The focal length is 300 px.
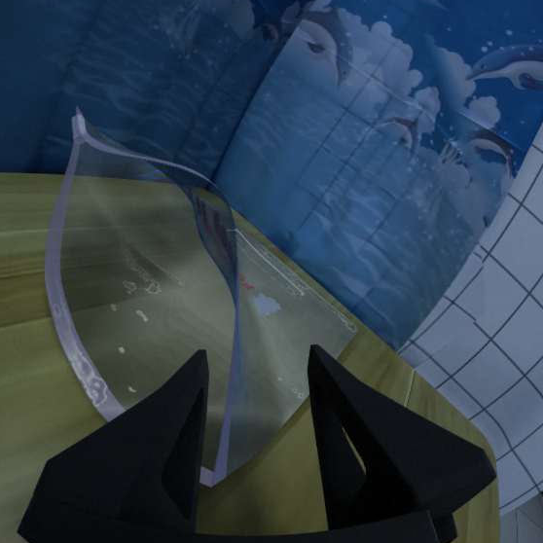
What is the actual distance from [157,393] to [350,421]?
50 millimetres

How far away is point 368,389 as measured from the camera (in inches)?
2.79

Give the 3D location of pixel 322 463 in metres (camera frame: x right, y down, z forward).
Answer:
(0.018, 0.065, 0.086)

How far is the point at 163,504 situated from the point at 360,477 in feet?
0.201

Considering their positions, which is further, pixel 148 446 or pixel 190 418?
pixel 190 418

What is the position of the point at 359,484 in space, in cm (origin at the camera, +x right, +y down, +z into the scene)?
(2.9, 6.9, 7.7)

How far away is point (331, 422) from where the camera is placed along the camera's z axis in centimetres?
9.2

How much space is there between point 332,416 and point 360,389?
0.095 feet

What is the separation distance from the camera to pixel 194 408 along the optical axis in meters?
0.096

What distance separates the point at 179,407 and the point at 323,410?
0.050 metres

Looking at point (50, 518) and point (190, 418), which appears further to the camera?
point (190, 418)

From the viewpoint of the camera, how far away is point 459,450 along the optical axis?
0.041 m

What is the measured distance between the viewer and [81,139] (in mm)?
142

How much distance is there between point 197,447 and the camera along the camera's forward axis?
3.42 inches

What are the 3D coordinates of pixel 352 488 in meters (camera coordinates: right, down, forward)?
(0.026, 0.070, 0.076)

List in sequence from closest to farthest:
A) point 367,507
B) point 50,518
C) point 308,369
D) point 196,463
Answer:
point 50,518 → point 367,507 → point 196,463 → point 308,369

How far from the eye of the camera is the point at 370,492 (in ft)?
0.161

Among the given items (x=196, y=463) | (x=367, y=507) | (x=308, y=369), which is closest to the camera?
(x=367, y=507)

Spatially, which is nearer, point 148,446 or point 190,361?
point 148,446

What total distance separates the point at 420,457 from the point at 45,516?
0.066 meters

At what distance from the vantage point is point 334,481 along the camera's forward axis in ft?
0.256

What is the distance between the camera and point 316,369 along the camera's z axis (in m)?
0.097
